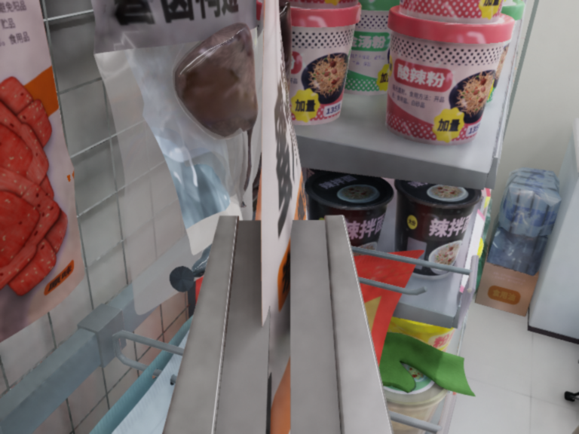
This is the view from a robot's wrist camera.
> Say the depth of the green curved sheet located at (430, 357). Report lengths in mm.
722 millimetres
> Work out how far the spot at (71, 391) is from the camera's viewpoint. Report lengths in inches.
15.2 inches
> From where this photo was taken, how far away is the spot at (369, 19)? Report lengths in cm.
61.4 centimetres
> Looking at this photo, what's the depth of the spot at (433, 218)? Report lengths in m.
0.589 metres
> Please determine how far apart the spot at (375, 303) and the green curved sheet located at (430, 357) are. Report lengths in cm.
20.1 centimetres
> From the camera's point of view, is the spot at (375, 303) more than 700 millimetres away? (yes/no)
No
